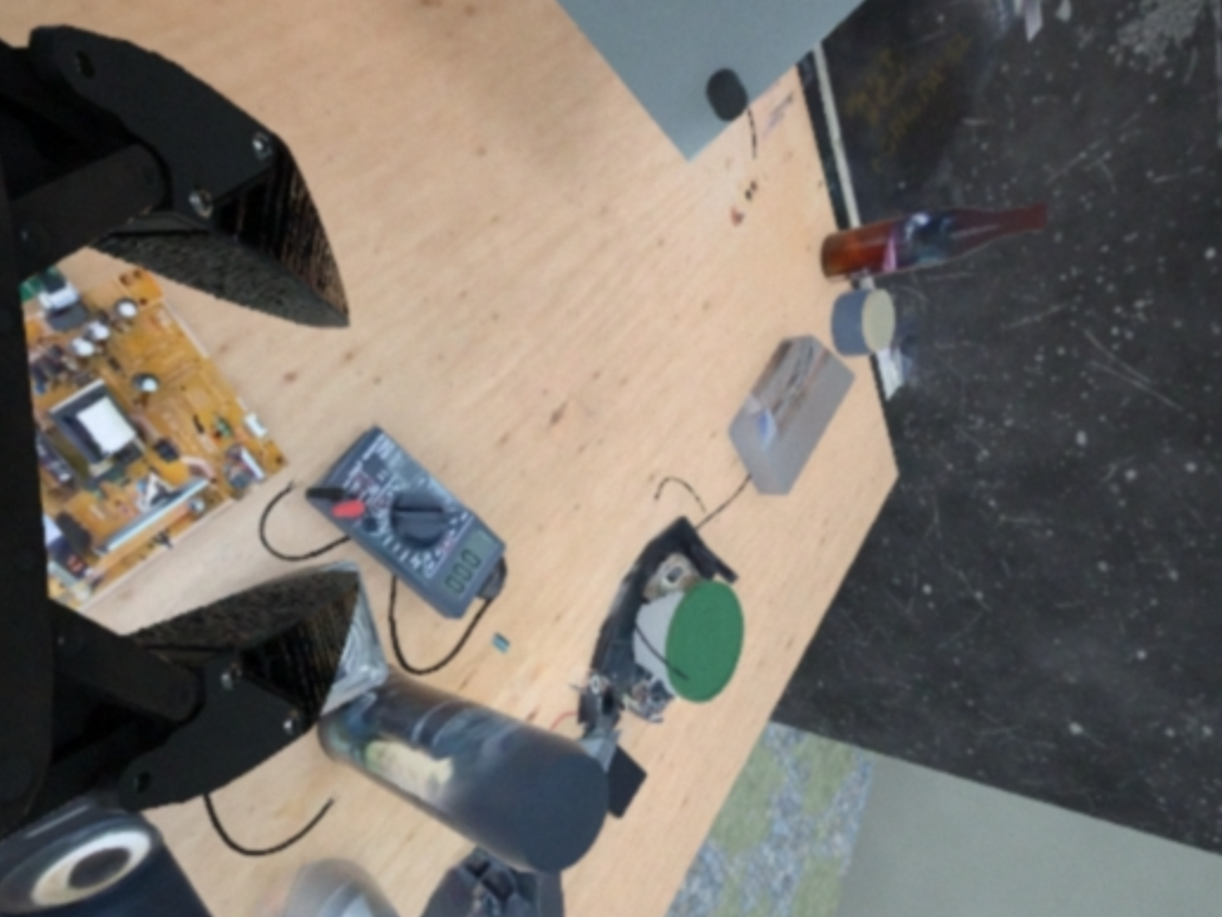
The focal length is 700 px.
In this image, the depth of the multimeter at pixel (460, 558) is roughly 47.5 centimeters.
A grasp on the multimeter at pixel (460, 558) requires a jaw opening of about 6.5 centimeters.
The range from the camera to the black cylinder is 34.0 centimeters.
